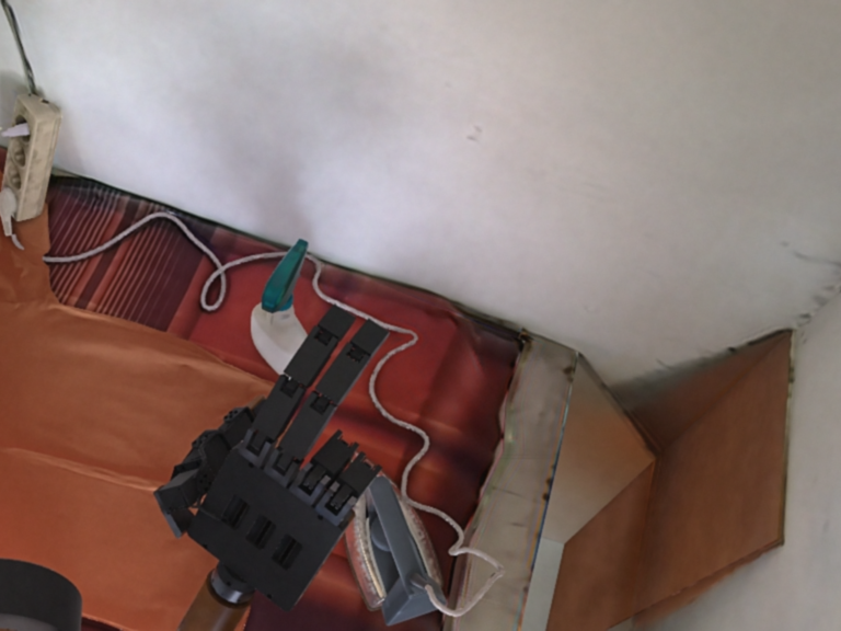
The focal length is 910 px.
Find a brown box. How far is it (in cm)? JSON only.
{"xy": [655, 546], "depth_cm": 136.1}
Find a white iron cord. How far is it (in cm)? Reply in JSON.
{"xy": [460, 541], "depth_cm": 115.1}
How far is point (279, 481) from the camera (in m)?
0.814
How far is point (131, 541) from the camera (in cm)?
114.9
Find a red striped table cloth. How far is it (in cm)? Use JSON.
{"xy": [468, 346], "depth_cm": 128.9}
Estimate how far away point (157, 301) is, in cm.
131.5
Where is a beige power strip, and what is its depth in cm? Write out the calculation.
Location: (24, 193)
Edges: (5, 161), (51, 170)
Apparent size = √((51 − 5)² + (170 − 161)²) = 47 px
Physical size ≈ 6.7 cm
Distance = focal length × physical size / apparent size = 910 × 6.7 / 47 = 129.7 cm
